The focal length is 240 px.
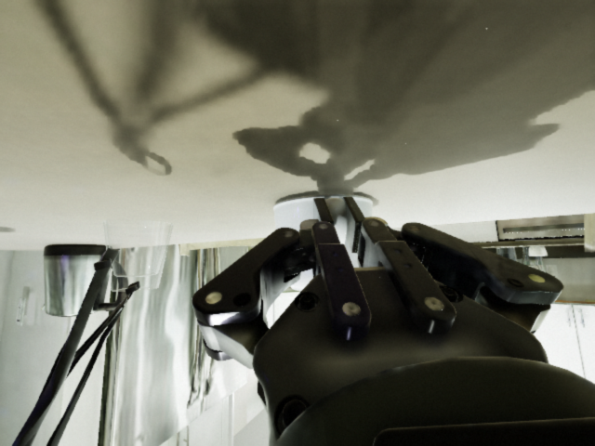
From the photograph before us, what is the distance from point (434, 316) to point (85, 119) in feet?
0.433

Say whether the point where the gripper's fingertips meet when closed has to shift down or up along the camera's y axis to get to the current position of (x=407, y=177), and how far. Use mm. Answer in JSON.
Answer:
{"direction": "up", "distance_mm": 21}

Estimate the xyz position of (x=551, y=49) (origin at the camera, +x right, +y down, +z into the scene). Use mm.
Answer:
(64, -44, 61)

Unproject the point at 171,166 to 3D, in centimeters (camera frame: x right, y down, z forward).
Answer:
(-6.8, -3.0, 13.1)

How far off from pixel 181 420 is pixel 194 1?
158.5 cm

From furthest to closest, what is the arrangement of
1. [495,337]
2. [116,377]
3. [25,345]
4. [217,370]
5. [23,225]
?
[217,370] → [25,345] → [116,377] → [23,225] → [495,337]

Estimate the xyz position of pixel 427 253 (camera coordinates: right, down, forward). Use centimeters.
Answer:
(6.7, 1.6, 12.5)

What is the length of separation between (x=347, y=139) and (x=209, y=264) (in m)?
1.444

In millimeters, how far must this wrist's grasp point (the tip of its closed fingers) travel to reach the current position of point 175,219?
217

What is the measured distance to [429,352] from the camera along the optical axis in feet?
0.219

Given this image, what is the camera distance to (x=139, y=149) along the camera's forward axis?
0.109 meters

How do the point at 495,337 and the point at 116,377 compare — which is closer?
the point at 495,337

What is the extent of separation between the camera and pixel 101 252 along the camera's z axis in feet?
2.142

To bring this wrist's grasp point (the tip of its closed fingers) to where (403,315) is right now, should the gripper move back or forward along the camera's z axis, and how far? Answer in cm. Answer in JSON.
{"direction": "back", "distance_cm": 9.2}

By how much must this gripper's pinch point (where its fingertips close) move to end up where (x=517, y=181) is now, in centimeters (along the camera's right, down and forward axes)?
(13.3, -2.1, 0.4)

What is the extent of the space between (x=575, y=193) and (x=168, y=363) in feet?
4.651

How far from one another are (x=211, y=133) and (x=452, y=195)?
204 millimetres

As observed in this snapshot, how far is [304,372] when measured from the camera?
63 millimetres

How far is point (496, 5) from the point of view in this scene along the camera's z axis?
1.96 inches

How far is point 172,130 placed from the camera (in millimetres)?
95

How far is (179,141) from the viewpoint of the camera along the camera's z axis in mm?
104

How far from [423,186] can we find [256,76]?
0.154 metres

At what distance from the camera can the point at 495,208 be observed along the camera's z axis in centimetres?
27.7

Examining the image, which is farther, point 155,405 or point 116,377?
point 155,405

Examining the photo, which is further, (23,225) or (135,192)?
(23,225)

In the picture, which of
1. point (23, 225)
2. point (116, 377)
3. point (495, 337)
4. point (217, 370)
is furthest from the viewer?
point (217, 370)

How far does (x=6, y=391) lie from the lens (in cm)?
109.1
